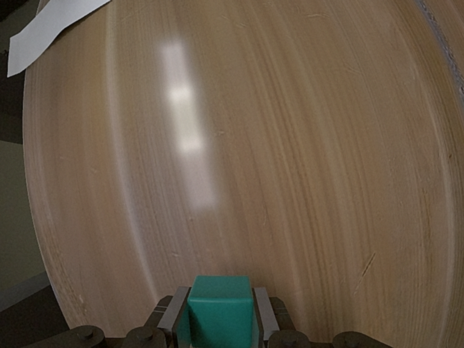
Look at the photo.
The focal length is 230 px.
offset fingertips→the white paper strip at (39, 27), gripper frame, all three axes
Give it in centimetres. left by 21.5 cm, up by 23.1 cm and forward by 6.7 cm
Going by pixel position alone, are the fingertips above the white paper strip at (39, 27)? no
